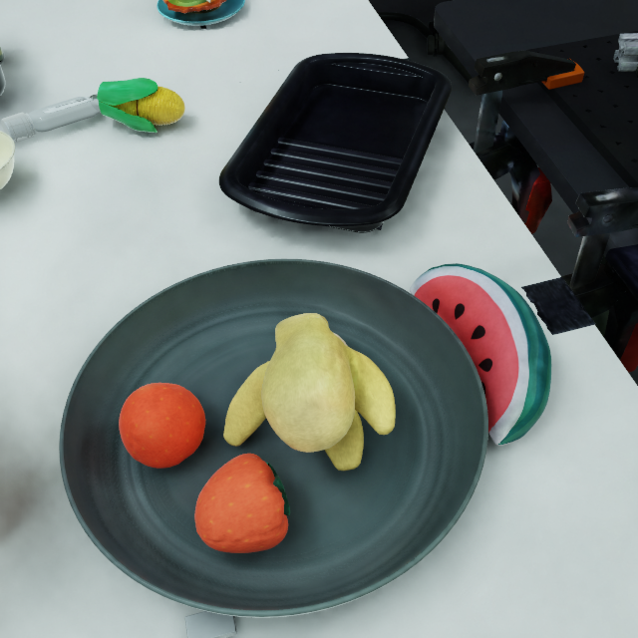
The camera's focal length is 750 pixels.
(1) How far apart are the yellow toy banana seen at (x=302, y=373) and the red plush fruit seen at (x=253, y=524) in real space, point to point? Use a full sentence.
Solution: The segment joining the yellow toy banana seen at (x=302, y=373) and the red plush fruit seen at (x=253, y=524) has a length of 81mm.
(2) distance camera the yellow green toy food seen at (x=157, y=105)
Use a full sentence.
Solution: From the lens, the yellow green toy food seen at (x=157, y=105) is about 681mm away.
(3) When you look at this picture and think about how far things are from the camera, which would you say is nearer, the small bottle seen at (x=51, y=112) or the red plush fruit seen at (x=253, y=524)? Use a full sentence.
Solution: Of the small bottle seen at (x=51, y=112) and the red plush fruit seen at (x=253, y=524), the lower depth value goes to the red plush fruit.
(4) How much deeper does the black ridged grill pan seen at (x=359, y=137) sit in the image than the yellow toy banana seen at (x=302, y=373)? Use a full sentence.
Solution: The black ridged grill pan seen at (x=359, y=137) is more remote from the camera than the yellow toy banana seen at (x=302, y=373) by 301mm.
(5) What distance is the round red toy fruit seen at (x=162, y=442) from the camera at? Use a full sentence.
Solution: Relative to the camera, the round red toy fruit seen at (x=162, y=442) sits at a depth of 422mm.
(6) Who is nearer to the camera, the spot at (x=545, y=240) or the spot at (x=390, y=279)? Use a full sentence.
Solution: Of the two, the spot at (x=545, y=240) and the spot at (x=390, y=279), the one nearest the camera is the spot at (x=390, y=279).
